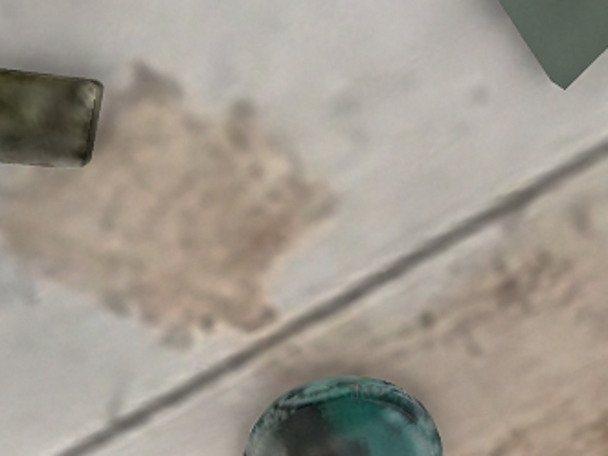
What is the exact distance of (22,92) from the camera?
3.64 inches

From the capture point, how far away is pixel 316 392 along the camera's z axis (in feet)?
0.341

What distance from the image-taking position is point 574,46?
0.086 m

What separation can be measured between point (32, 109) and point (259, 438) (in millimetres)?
53

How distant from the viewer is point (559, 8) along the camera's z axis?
0.085 meters

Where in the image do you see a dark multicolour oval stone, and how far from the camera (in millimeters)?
(340, 442), 104 millimeters

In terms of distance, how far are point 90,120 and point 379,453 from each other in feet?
0.198

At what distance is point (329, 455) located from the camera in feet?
0.344

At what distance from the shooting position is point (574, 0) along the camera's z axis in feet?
0.276

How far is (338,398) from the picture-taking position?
0.338ft

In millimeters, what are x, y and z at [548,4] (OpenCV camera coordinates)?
(29, -27, 85)

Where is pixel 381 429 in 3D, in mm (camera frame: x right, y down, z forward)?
(11, 30, 103)

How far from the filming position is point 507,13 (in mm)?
85

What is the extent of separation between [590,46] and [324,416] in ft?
0.203

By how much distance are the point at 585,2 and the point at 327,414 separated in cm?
6.5
